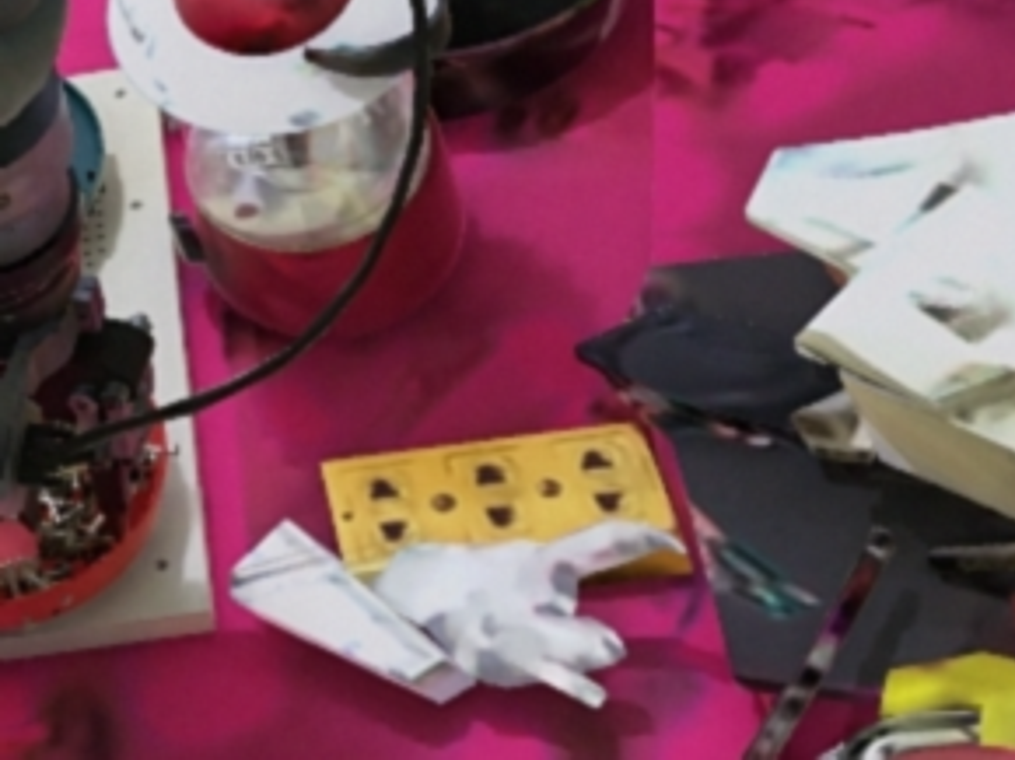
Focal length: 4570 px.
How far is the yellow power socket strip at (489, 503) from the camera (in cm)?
178.1
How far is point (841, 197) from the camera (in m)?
1.77
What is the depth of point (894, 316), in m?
1.73
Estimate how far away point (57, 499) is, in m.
1.80
